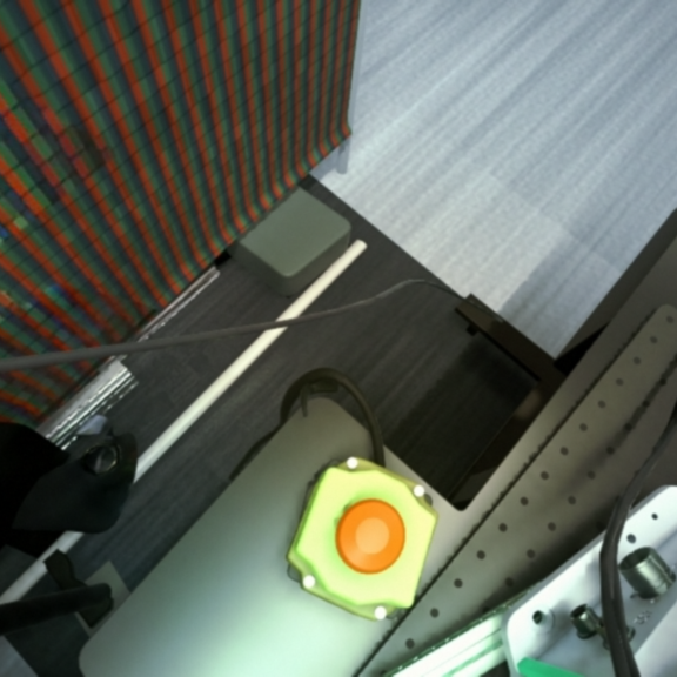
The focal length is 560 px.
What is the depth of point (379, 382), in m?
1.325
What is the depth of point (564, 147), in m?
1.598
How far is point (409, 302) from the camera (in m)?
1.401
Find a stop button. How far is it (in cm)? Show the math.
Location: (371, 507)
Edge pixels: (339, 607), (385, 468)
Size in pixels = √((385 - 339)² + (607 - 468)²) = 146 px
Physical size ≈ 9.0 cm
Distance = focal length · physical size / size in pixels = 560 · 9.0 / 146 = 34.5 cm
